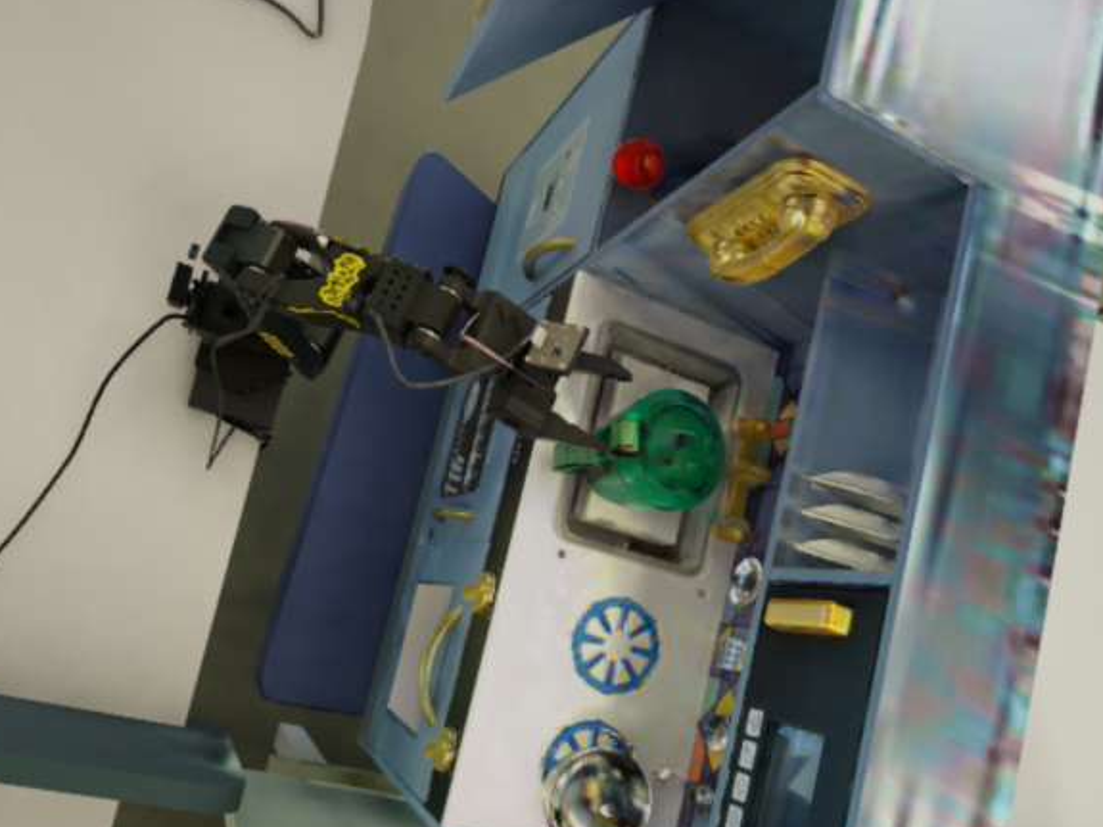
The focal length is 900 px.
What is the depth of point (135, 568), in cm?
83.4
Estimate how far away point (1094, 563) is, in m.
1.50
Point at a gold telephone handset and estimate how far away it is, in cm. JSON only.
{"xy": [802, 212], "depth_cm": 59.5}
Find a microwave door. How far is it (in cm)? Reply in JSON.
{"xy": [800, 695], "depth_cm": 58.7}
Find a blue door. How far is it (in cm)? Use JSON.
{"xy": [557, 225], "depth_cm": 94.4}
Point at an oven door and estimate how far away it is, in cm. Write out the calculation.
Location: (413, 701)
Opposite edges: (395, 774), (452, 543)
Apparent span = √((452 - 395)² + (774 - 543)²) = 238 px
Physical span ≈ 25.4 cm
Distance = focal length · physical span / apparent span = 900 · 25.4 / 238 = 96.1 cm
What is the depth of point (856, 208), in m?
0.60
